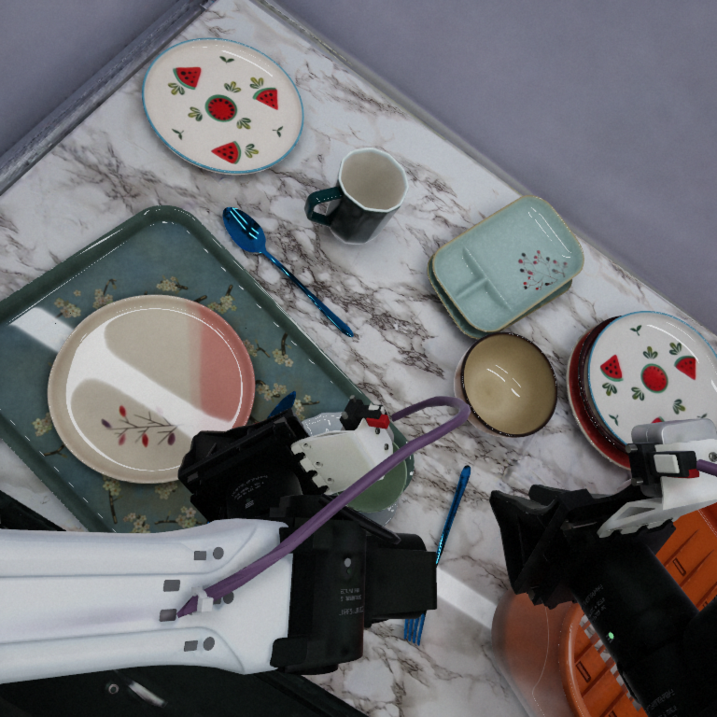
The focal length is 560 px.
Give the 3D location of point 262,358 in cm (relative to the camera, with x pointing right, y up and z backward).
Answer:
(-11.3, -0.1, -66.0)

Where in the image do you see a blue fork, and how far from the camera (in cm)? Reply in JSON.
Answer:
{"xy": [457, 497], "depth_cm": 67.8}

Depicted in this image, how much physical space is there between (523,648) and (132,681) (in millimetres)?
389

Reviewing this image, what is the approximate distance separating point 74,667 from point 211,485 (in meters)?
0.224

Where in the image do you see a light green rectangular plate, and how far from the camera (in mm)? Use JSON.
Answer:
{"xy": [484, 284], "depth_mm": 754}

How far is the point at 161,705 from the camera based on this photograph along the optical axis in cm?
53.8

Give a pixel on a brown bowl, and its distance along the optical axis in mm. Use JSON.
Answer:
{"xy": [509, 386], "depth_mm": 733}

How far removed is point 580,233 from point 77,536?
33.62 inches

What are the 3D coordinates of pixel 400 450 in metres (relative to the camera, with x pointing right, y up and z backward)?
(0.020, -0.044, -0.265)

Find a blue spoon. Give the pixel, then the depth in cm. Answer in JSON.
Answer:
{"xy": [252, 236], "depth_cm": 70.4}

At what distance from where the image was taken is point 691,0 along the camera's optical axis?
0.570 meters

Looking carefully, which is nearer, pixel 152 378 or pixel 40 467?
pixel 40 467

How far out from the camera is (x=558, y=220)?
0.789 m

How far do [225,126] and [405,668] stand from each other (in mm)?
694

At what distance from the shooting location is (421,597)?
1.151 ft

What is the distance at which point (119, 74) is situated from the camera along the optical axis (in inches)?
28.79

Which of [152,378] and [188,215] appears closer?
[152,378]

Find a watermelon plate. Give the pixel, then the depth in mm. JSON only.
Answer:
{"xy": [211, 82], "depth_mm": 745}

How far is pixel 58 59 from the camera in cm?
67.0

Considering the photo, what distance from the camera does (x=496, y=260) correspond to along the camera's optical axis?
30.41 inches

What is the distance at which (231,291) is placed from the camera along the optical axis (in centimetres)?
67.2
